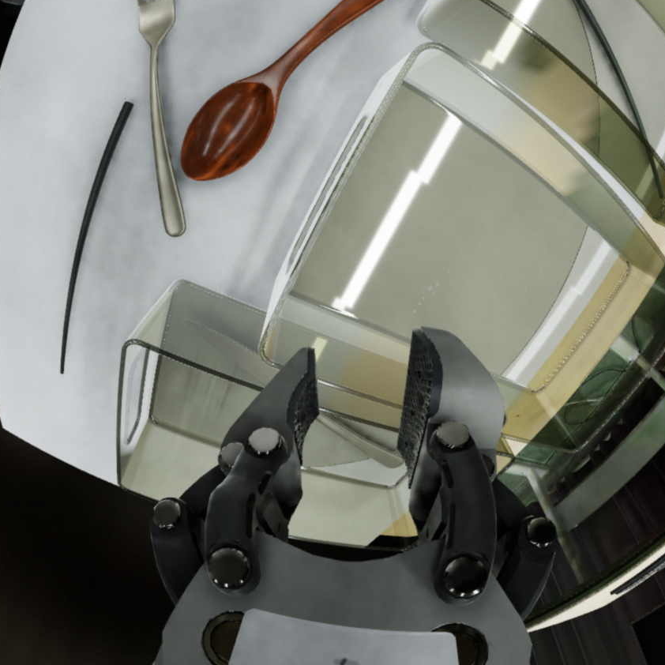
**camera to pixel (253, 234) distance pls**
The camera is 20.7 cm from pixel (253, 234).

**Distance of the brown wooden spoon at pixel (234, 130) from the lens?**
Looks like 17.1 cm.

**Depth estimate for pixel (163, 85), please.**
Looks like 15.4 cm.

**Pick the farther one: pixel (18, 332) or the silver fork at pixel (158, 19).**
Pixel (18, 332) is farther.

